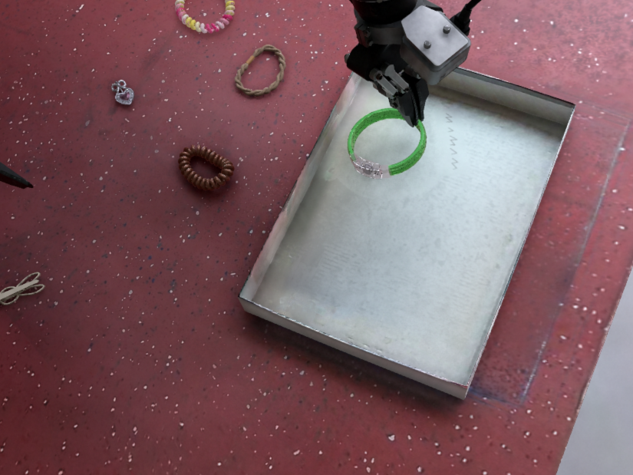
<question>What's the distance from my viewpoint to the brown spiral hair tie at pixel 227,166?</question>
<answer>79.7 cm.</answer>
<question>How far away from the viewer does the green bangle at pixel 367,169 sit?</question>
<answer>76.5 cm.</answer>
<question>Along the viewing direction, how far away is the brown braided hair tie at pixel 272,86?</question>
<answer>84.8 cm.</answer>
